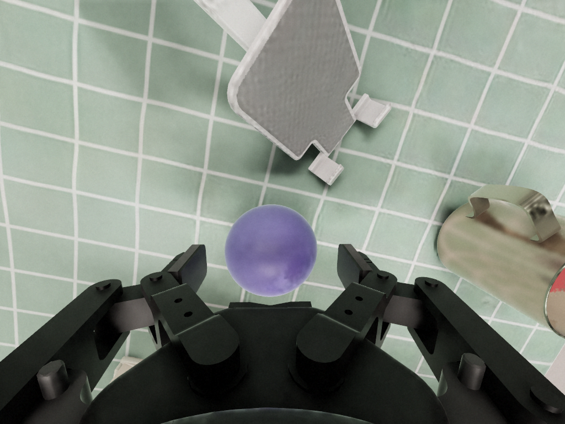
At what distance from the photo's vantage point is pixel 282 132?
126 mm

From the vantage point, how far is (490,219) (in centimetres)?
15.7

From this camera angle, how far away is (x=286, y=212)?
0.144 metres

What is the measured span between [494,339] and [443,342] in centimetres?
1.4

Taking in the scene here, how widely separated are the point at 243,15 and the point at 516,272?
19.8 centimetres

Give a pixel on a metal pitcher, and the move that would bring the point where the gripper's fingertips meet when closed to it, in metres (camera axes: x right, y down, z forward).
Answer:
(512, 242), offset (0.147, -0.010, -0.015)

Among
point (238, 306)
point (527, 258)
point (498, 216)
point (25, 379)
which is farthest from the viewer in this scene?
point (498, 216)

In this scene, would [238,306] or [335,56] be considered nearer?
[238,306]

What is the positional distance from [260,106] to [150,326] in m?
0.110

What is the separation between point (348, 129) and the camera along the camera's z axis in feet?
0.544

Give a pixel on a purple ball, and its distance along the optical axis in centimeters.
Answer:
[263, 238], 13.0 centimeters

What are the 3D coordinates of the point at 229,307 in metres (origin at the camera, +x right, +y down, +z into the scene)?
(-0.019, 0.035, 0.083)

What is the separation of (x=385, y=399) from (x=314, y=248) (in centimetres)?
9.5

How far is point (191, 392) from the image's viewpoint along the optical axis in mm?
53

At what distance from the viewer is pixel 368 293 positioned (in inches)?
3.19

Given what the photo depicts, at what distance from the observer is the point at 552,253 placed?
0.120 m

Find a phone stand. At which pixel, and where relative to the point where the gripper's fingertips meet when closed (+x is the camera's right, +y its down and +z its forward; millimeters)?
[309,56], offset (19, -102, -46)

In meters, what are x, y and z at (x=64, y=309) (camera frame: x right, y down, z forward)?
(-0.076, 0.034, 0.079)

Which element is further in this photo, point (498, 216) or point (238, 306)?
point (498, 216)

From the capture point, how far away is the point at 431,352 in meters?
0.086
